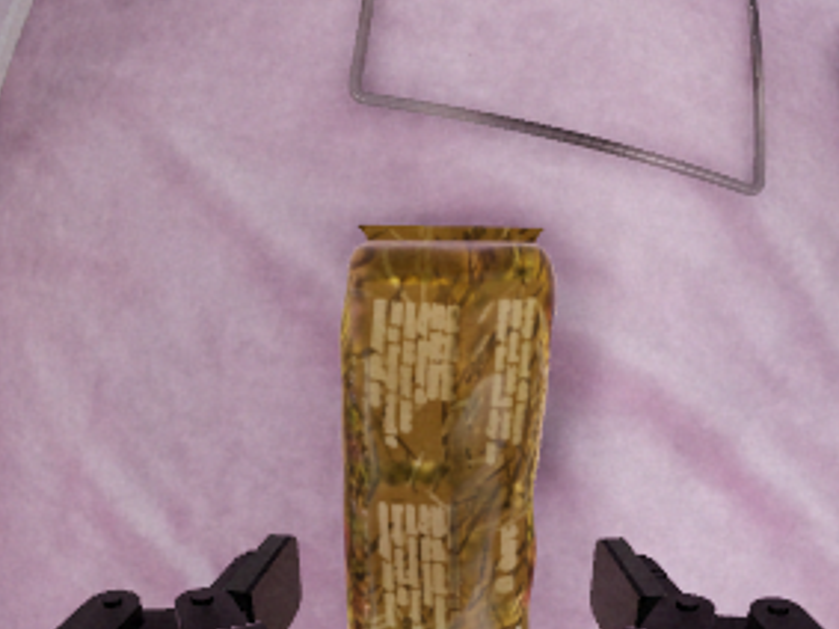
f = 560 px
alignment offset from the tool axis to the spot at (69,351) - Left by 14 centimeters, up by 6 centimeters.
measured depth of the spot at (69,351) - 19 centimeters.
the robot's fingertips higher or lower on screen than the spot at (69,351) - Lower.
